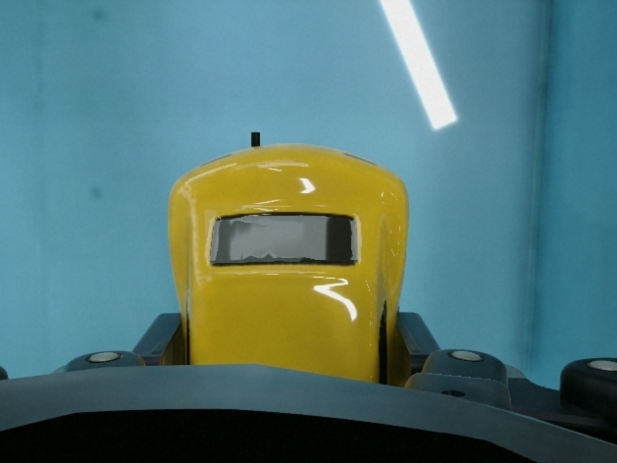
What distance separates the surface at (x=304, y=54) from the camera?
27.0 cm.

distance the surface at (x=394, y=310) and the surface at (x=595, y=6)
15.3 cm.

Let me know the depth of the surface at (x=394, y=310).
13.6 cm.

